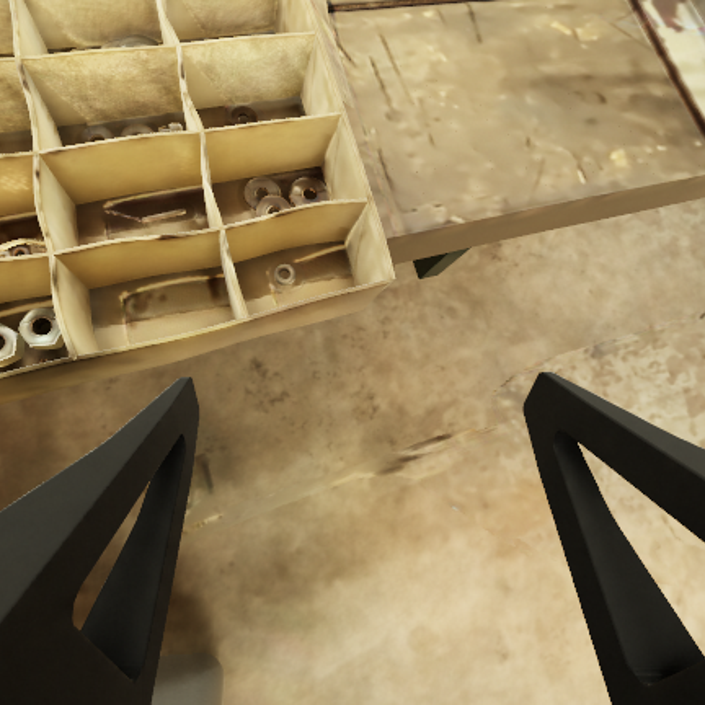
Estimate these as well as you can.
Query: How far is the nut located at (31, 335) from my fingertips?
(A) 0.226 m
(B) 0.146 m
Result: (B)
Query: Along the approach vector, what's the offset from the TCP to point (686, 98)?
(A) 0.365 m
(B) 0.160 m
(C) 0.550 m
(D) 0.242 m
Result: (D)
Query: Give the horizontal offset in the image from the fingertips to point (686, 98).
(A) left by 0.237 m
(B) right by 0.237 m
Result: (B)
